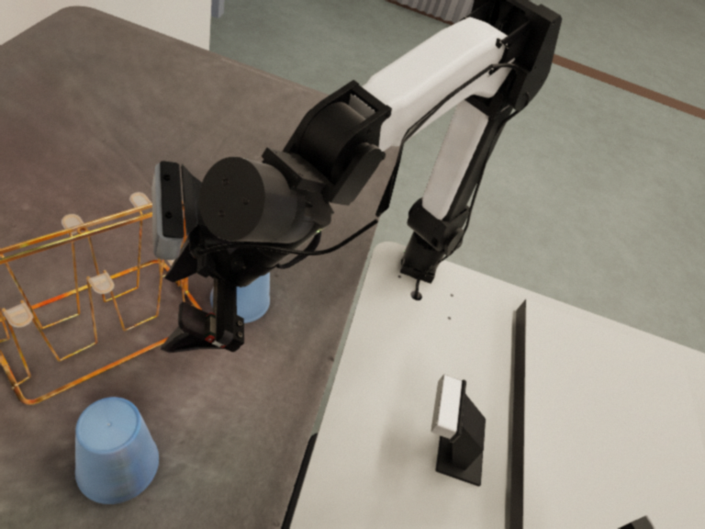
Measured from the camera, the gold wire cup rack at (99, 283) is 55.3 centimetres away.
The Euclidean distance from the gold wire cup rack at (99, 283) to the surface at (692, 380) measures 90.4 centimetres.
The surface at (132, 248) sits 76.4 centimetres from the camera.
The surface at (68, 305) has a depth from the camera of 68.3 centimetres.
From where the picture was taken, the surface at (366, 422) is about 68.2 centimetres away.
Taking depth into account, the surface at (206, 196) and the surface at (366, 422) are 40.6 centimetres apart.
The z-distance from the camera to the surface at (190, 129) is 96.4 centimetres.
